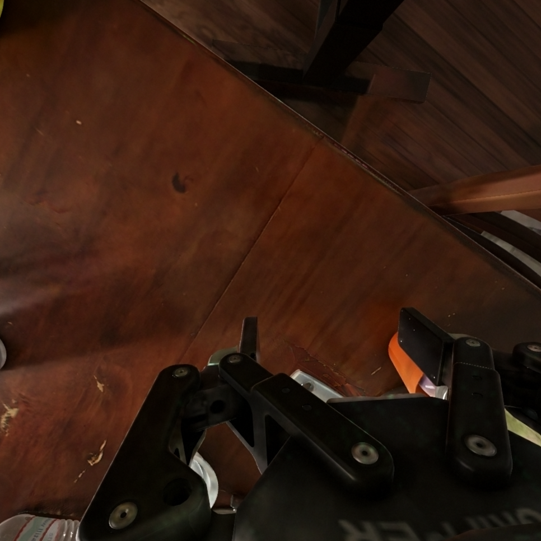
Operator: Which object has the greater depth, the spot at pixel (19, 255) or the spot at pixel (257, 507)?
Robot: the spot at pixel (19, 255)
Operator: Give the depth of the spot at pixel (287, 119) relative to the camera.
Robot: 30.4 cm
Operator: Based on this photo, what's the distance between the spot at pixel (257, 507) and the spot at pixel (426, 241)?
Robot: 34.3 cm
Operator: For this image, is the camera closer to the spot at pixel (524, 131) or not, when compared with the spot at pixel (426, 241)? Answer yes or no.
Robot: no
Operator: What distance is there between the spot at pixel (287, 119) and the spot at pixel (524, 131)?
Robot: 114.9 cm
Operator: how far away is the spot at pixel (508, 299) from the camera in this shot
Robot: 36.9 cm
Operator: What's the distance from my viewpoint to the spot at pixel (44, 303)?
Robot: 35.0 cm
